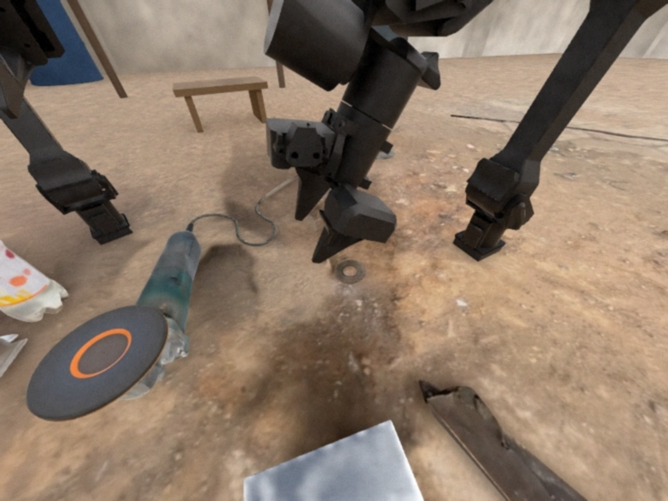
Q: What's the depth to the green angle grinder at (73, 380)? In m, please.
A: 0.205 m
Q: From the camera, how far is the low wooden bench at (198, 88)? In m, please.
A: 0.953 m
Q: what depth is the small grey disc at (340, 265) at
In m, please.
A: 0.431 m
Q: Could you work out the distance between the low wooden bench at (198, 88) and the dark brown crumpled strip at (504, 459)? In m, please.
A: 1.340 m
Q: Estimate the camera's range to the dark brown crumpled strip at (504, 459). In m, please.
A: 0.225 m
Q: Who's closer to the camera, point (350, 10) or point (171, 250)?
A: point (350, 10)
